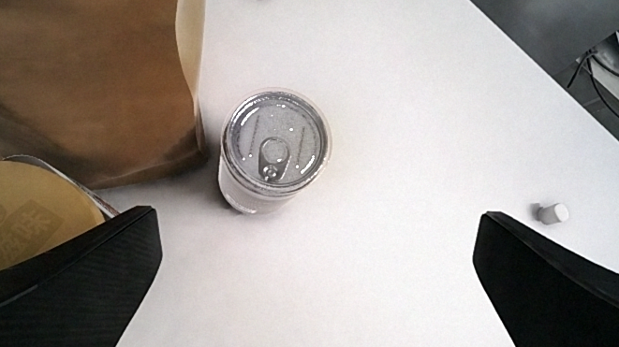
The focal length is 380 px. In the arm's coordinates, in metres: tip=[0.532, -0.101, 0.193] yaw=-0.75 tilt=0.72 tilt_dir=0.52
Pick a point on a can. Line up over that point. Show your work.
Can: at (266, 166)
Where the gripper would land: (250, 253)
Offset right in the image ~ -0.005 m (measured parallel to the ground, though from here the point appears right of the landing spot)
Offset up in the image ~ 0.049 m
Image right, in the arm's axes = (cos(yaw), sin(yaw)) = (cos(-0.75), sin(-0.75)) = (0.732, -0.682)
Image up, in the arm's axes = (-sin(yaw), cos(yaw)) = (0.682, 0.732)
Move = offset right * image right + offset up * image up = -0.005 * (0.732, -0.682) + 0.049 * (0.682, 0.732) = (0.030, 0.039) m
New position = tip + move = (0.532, -0.101) + (0.030, 0.039) = (0.562, -0.062) m
Distance to move = sqrt(0.030**2 + 0.039**2) = 0.049 m
Lined up before moving (within 0.02 m)? 0.049 >= 0.02, so no
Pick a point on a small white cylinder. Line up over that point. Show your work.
Small white cylinder: at (557, 214)
Where the gripper would land: (250, 253)
Offset right in the image ~ 0.325 m
Offset up in the image ~ 0.049 m
Image right, in the arm's axes = (cos(yaw), sin(yaw)) = (cos(-0.75), sin(-0.75)) = (0.732, -0.682)
Image up, in the arm's axes = (-sin(yaw), cos(yaw)) = (0.682, 0.732)
Move = offset right * image right + offset up * image up = 0.325 * (0.732, -0.682) + 0.049 * (0.682, 0.732) = (0.271, -0.186) m
New position = tip + move = (0.532, -0.101) + (0.271, -0.186) = (0.803, -0.287) m
Distance to move = sqrt(0.271**2 + (-0.186)**2) = 0.329 m
Lined up before moving (within 0.02 m)? 0.329 >= 0.02, so no
